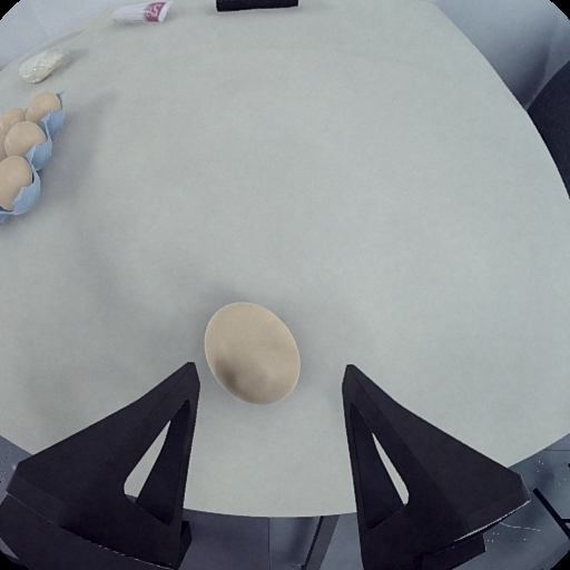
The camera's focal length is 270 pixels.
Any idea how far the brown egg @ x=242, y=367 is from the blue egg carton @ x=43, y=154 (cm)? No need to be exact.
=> Best guess: 26 centimeters.
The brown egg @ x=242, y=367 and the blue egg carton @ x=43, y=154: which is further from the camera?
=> The blue egg carton is further.
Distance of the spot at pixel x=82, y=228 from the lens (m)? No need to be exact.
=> 0.16 meters.
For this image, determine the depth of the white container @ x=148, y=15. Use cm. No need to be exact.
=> It's roughly 22 centimeters from the lens.
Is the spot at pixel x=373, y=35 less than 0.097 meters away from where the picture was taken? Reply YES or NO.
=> NO.
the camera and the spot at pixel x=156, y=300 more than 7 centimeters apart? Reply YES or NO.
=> YES.
